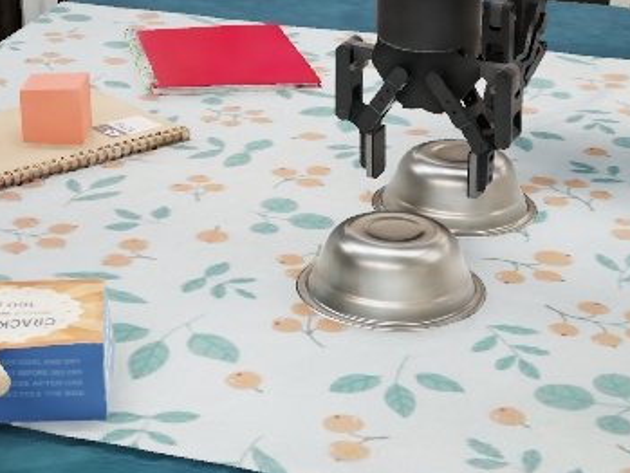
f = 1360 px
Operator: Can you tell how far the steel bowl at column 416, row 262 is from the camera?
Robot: 2.9 feet
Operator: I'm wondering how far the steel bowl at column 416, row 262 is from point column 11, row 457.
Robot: 1.0 feet
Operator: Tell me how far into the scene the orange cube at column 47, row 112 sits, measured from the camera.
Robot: 3.8 feet
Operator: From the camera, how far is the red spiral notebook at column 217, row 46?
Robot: 4.8 feet
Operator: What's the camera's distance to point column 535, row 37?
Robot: 3.7 feet
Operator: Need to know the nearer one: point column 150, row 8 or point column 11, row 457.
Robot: point column 11, row 457
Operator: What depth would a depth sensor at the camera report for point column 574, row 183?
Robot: 3.7 feet
